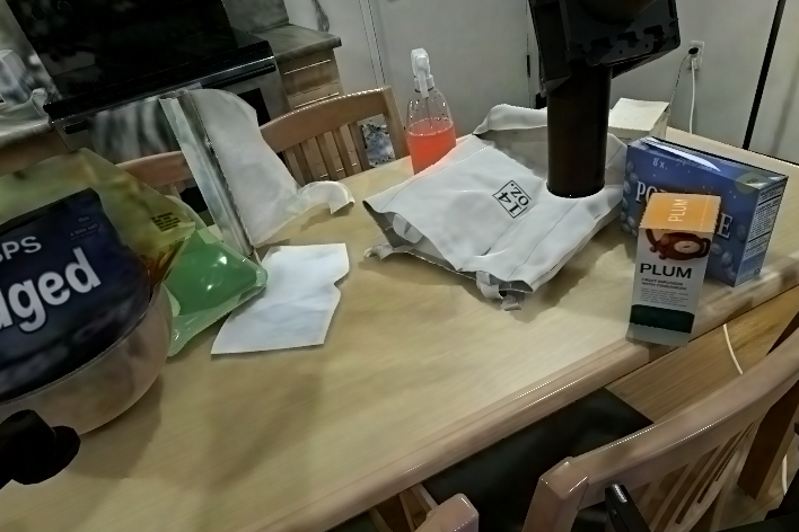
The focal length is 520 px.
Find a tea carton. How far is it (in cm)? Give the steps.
Location: (669, 263)
Opposite edges: (651, 342), (684, 192)
Apparent size = √((684 − 651)² + (342 − 192)²) = 154 px
Actual size ≈ 17.4 cm
Depth = focal length × actual size ÷ apparent size = 520 × 17.4 ÷ 154 = 58.8 cm
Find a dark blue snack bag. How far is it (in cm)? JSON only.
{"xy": [22, 333], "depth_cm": 48.8}
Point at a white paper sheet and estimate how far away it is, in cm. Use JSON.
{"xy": [315, 272], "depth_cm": 84.8}
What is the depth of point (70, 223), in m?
0.485
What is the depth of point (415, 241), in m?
0.832
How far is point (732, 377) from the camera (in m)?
1.475
